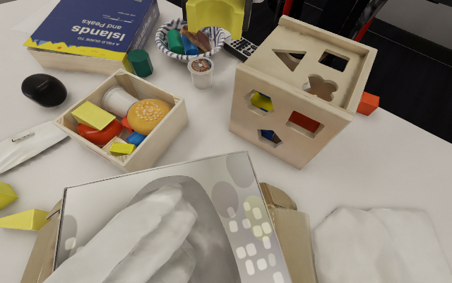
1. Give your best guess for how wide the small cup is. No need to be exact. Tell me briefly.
Close to 4 centimetres.
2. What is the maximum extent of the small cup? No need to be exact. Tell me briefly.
I'd guess 6 centimetres.
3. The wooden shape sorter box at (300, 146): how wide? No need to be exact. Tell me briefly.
It's about 14 centimetres across.
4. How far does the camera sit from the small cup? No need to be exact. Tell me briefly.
The small cup sits about 36 centimetres away.
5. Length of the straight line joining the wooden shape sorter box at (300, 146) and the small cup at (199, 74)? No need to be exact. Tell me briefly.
About 22 centimetres.
